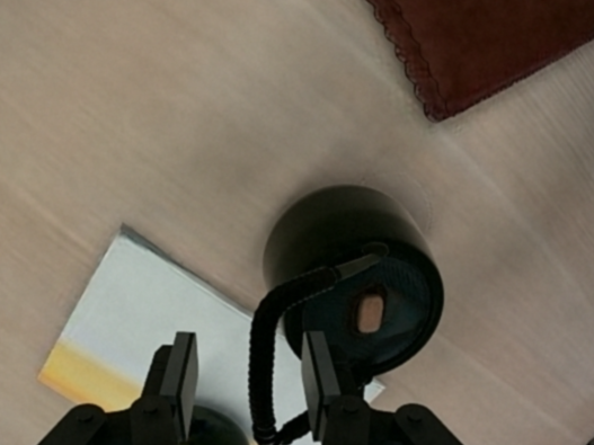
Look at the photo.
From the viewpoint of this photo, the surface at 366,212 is 207 mm away.
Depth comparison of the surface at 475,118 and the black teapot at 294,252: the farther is the surface at 475,118.
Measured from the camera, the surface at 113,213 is 241 mm away.
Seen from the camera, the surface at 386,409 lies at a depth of 319 mm.
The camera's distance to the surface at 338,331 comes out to 205 mm.
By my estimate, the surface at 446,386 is 319 mm from the camera.
